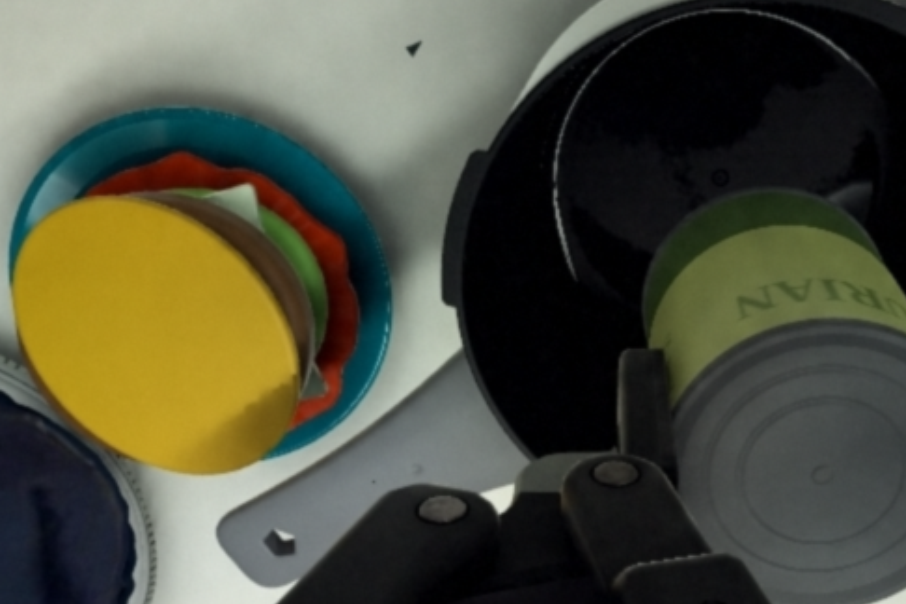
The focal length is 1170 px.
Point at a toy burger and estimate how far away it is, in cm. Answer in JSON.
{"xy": [144, 273], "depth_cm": 26.3}
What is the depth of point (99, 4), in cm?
28.8
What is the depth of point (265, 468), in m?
0.337
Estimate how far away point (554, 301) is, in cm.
29.6
